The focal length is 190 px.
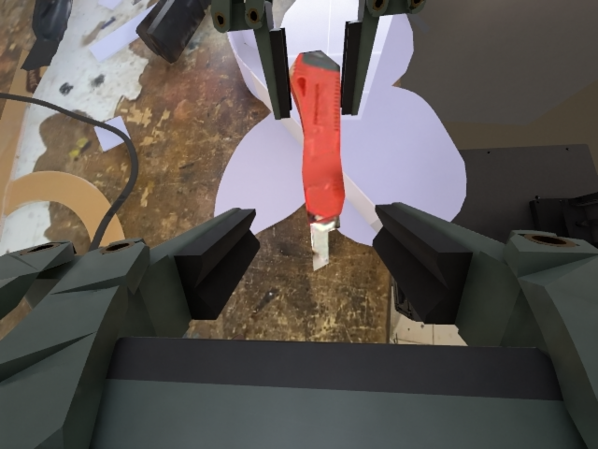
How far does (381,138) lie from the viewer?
286mm

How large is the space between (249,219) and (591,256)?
0.09 metres

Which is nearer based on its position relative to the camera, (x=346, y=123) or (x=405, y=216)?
(x=405, y=216)

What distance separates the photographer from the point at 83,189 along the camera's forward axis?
31.2 centimetres

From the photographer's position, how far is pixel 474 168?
619 mm

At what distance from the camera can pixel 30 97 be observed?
0.34m

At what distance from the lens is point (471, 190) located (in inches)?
23.89

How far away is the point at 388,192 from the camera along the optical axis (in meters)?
0.27

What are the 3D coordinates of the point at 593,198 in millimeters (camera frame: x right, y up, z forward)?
(725, 63, 475)

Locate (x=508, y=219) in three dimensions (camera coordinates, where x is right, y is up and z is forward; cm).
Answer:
(63.0, 1.5, 58.1)

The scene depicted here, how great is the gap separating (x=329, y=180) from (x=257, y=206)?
16.3 cm

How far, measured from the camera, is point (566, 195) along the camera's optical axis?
0.58 metres

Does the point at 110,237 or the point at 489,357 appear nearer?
the point at 489,357

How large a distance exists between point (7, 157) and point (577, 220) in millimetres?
1263

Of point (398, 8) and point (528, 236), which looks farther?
point (398, 8)

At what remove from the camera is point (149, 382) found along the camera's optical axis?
2.0cm

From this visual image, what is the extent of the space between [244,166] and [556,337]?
0.32 metres
